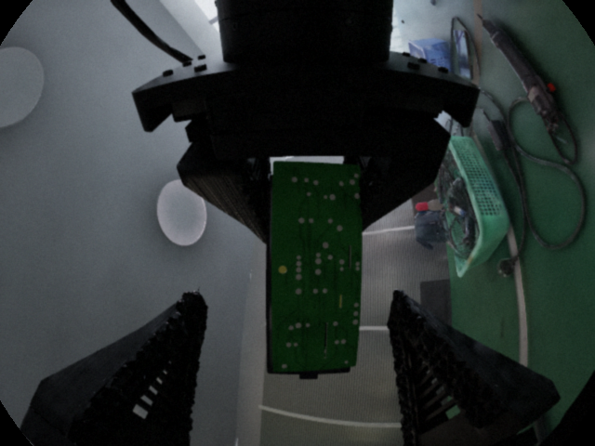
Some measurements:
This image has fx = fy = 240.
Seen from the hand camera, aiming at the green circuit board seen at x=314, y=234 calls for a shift up.
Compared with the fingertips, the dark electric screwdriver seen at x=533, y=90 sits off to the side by 35 cm to the right.
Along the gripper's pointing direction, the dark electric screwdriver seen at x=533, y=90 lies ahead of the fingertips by 19 cm.
